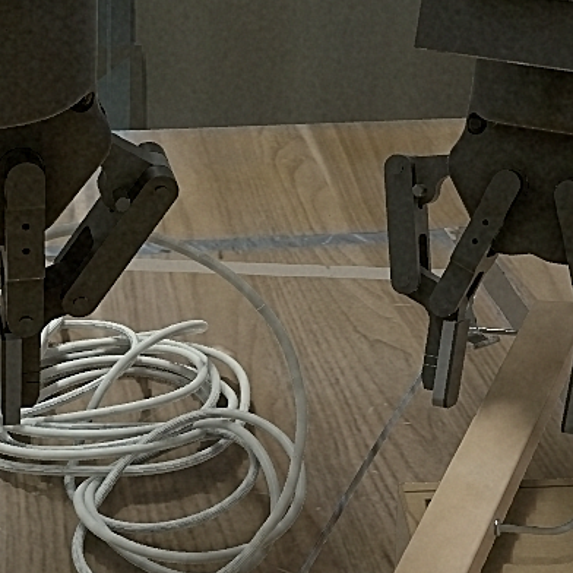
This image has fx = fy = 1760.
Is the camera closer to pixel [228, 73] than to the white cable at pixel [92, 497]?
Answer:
No.
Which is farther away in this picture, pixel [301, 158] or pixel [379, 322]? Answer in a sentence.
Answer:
Of pixel [301, 158] and pixel [379, 322], the one with the larger depth is pixel [301, 158].
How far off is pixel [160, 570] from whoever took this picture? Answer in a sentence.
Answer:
Pixel [160, 570] appears at a camera distance of 78.6 centimetres.
